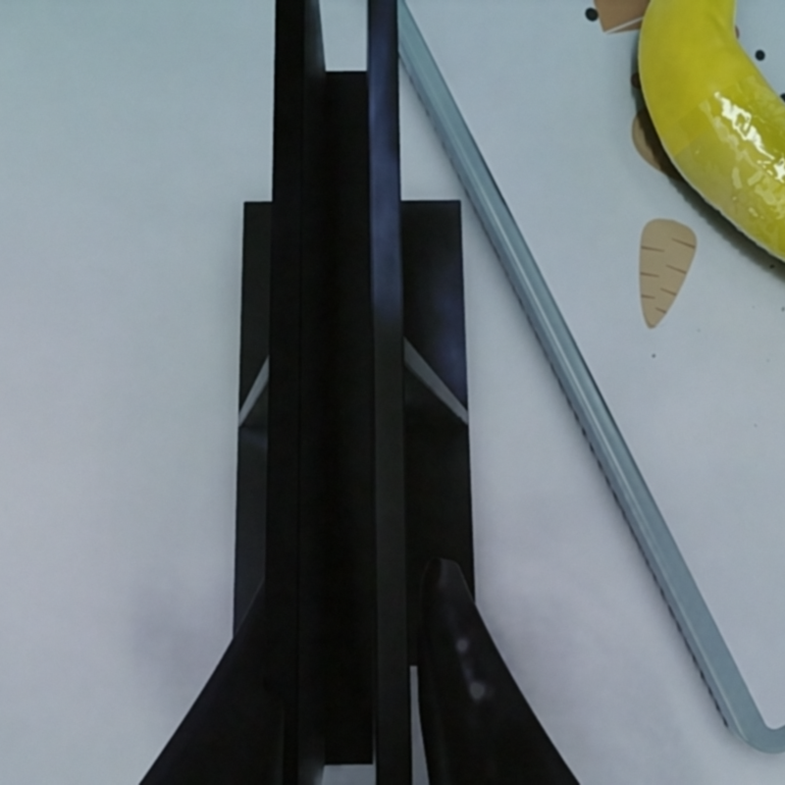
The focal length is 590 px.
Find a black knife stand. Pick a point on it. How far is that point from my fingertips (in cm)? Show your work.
Where the fingertips would meet: at (345, 584), depth ≈ 11.0 cm
Black knife stand: at (314, 444), depth ≈ 10.4 cm
Ahead = object depth - fingertip depth = 10.4 - 11.0 = -0.6 cm
Right of the fingertips ≈ -0.5 cm
Down from the fingertips ≈ -2.6 cm
Distance = sqrt(ahead^2 + right^2 + down^2) = sqrt((-0.6)^2 + (-0.5)^2 + (-2.6)^2) = 2.7 cm
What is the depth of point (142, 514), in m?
0.234
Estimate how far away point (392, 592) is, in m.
0.079
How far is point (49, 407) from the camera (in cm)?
24.0
